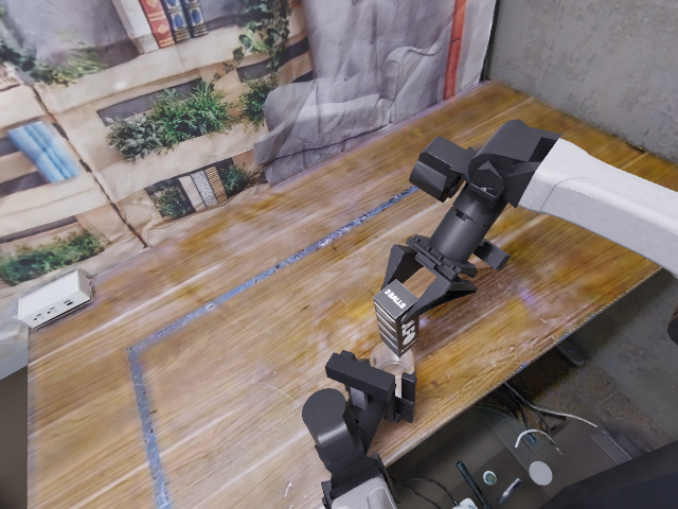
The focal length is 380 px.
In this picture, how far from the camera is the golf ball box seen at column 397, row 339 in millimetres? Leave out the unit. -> 521
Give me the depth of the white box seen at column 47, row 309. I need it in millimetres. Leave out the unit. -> 869
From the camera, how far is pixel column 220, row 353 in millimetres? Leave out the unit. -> 767
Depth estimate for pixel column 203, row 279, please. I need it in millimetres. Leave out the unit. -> 896
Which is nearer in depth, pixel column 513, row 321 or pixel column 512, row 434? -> pixel column 513, row 321
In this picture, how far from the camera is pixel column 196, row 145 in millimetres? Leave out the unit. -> 857
